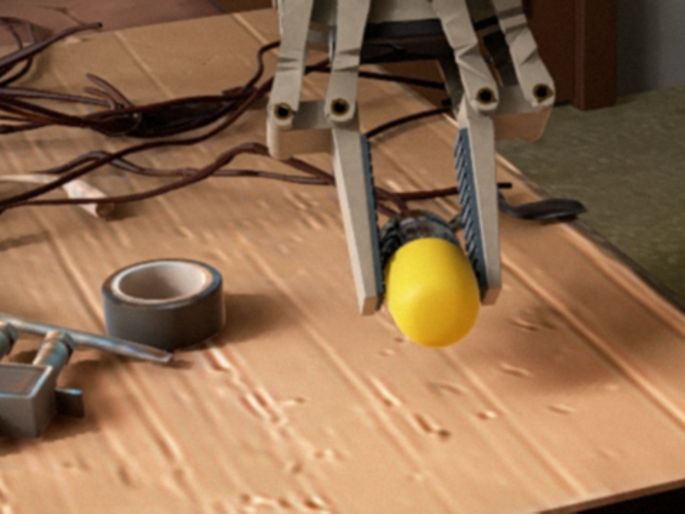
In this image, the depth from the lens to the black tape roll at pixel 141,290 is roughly 65.8cm.
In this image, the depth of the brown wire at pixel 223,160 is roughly 70.7cm.
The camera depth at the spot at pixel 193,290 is 65.7cm.
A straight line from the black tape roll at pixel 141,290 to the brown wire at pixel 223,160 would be 7.4cm long.
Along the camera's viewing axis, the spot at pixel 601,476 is 54.4cm out.
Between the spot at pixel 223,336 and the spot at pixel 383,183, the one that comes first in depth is the spot at pixel 223,336.
